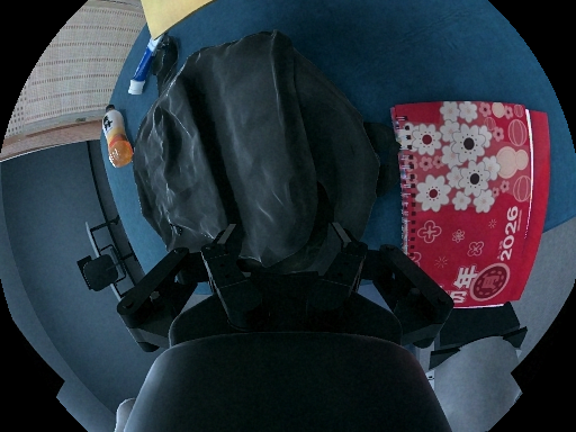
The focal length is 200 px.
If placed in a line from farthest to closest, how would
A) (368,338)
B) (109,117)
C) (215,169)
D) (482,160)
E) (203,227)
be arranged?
(109,117) → (203,227) → (215,169) → (482,160) → (368,338)

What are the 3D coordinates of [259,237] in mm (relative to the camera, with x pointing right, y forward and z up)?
(-34, 237, -26)

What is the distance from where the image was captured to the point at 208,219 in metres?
0.265

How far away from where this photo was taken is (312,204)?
172 millimetres

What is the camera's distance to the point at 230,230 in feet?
0.447

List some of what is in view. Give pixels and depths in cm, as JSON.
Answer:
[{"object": "drink bottle", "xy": [116, 136], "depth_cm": 35.3}, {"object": "red spiral calendar", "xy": [501, 203], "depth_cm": 10.9}]

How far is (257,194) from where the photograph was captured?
0.215 metres

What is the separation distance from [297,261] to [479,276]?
0.217 m

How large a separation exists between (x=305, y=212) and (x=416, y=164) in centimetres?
10.6

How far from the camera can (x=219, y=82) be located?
18.9 centimetres

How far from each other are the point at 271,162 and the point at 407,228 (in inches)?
5.33

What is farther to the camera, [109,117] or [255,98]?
[109,117]

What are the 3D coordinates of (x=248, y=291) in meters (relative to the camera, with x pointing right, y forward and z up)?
(-0.013, 0.063, -0.025)

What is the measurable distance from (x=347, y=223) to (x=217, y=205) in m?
0.156

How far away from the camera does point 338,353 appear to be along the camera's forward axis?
2.4 centimetres

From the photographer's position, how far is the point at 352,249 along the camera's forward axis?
4.19 inches

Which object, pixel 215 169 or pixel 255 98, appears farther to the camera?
pixel 215 169

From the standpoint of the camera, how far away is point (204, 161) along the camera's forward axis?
22.6 centimetres
